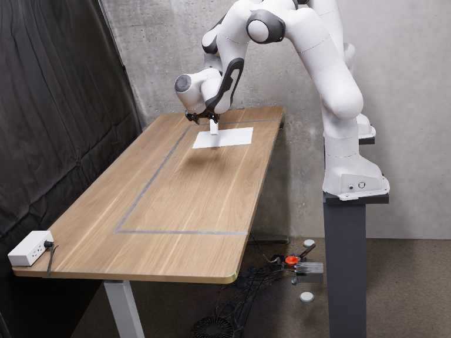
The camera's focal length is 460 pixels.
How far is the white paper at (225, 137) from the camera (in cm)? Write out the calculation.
True span ≈ 27.9 cm
Opposite edges: (195, 140), (251, 135)
Span in pixels = √((251 - 195)² + (140 - 135)²) = 56 px
Depth = focal length × true span / span in pixels = 460 × 27.9 / 56 = 229.2 cm
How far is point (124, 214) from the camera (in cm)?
169.2
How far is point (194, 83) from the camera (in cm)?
166.6
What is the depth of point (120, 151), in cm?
241.9
